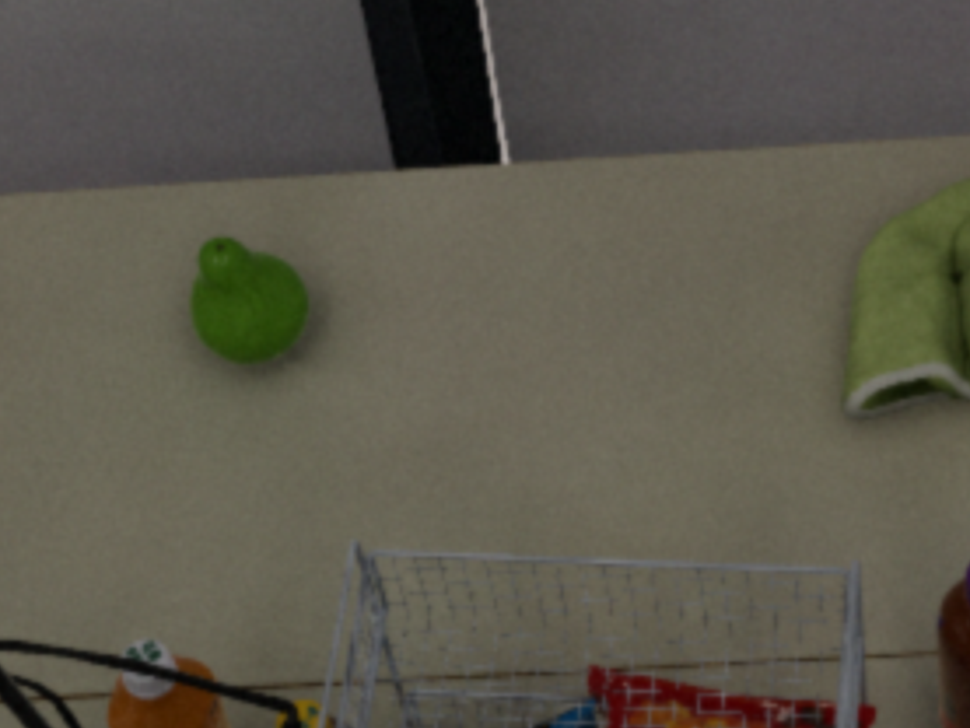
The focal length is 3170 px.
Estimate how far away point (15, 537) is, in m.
2.01
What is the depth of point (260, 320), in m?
2.02
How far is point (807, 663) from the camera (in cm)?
189.4
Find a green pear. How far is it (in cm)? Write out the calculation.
Location: (264, 313)
Opposite edges: (193, 285), (304, 328)
Size in pixels = √((304 - 193)² + (328 - 285)²) = 119 px
Physical size ≈ 7.7 cm
Depth = focal length × physical size / size in pixels = 3170 × 7.7 / 119 = 205.1 cm
